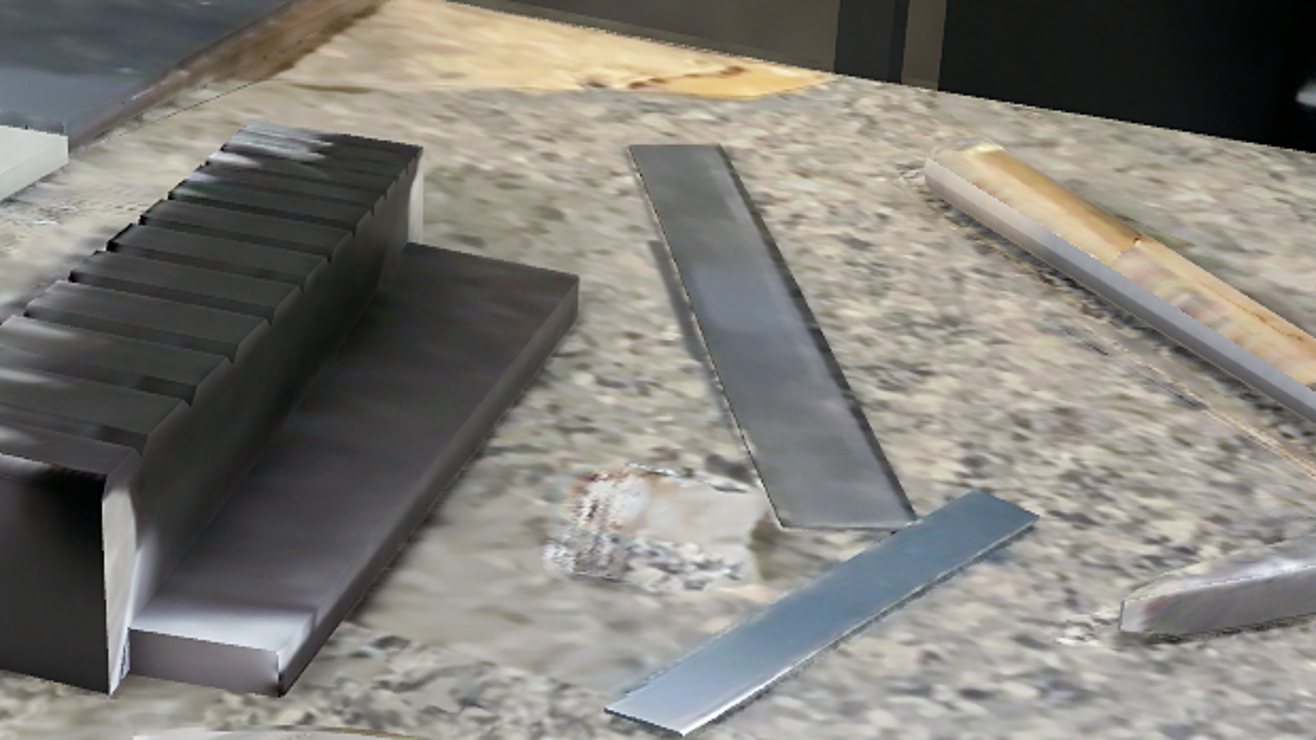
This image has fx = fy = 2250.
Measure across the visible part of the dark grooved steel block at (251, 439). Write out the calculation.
Physical size ≈ 11.2 cm
Edges: (53, 284), (395, 551)
Size in pixels = √((395 - 53)² + (551 - 284)²) = 434 px
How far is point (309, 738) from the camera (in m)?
0.496
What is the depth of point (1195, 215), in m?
0.812
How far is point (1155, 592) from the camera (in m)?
0.557
